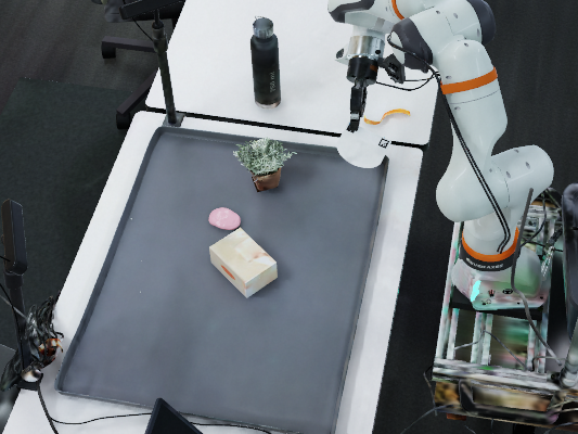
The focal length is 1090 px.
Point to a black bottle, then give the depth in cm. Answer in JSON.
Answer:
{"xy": [271, 88], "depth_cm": 282.2}

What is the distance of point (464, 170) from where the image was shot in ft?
7.14

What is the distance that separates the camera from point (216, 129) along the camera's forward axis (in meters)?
2.83

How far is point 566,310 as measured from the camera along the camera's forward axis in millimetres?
2477

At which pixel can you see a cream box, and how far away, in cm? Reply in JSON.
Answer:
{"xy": [231, 254], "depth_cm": 250.4}

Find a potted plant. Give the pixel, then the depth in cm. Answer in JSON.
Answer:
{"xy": [266, 160], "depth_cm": 261.0}

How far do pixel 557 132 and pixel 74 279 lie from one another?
1.97 meters

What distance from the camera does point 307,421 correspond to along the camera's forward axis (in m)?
2.30

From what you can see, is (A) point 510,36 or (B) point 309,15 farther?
(A) point 510,36

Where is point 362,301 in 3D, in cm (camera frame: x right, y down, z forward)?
(16.8, 19.2, 248.6)

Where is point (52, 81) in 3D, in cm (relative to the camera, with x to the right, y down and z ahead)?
(-87.4, -49.9, 404.3)

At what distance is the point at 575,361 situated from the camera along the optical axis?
7.378 feet

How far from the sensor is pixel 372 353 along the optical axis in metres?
2.40

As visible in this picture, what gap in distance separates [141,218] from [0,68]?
171.0cm

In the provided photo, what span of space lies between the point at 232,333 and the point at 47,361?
16.03 inches

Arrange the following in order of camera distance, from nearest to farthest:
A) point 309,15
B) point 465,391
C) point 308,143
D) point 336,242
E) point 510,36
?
point 465,391 → point 336,242 → point 308,143 → point 309,15 → point 510,36

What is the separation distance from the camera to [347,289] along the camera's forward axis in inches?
98.61

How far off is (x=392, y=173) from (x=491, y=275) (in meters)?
0.45

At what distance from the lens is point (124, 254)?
8.492 feet

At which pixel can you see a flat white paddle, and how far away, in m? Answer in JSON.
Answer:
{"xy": [359, 155], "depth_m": 2.618}

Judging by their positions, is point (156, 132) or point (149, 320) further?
point (156, 132)
